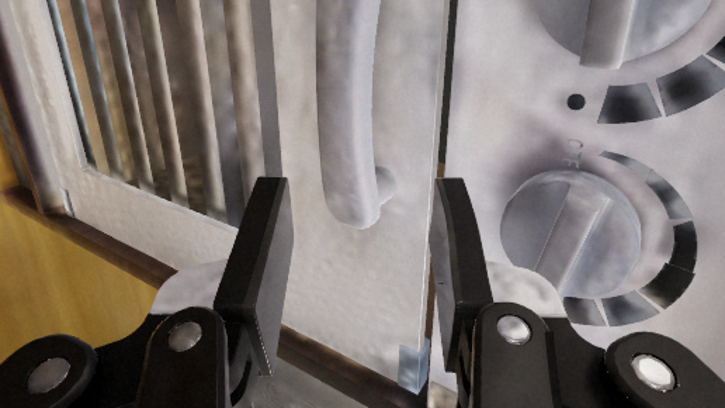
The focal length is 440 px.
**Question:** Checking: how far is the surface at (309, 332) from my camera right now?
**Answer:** about 237 millimeters

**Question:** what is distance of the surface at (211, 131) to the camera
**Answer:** about 235 millimeters

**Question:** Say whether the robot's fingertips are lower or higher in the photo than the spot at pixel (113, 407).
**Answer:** higher

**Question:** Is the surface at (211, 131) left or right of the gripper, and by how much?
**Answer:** 81 millimeters to the left

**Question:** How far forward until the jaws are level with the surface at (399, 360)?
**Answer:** about 32 millimeters

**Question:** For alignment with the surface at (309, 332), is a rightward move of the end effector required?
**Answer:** no

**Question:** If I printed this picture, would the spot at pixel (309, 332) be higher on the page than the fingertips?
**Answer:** no

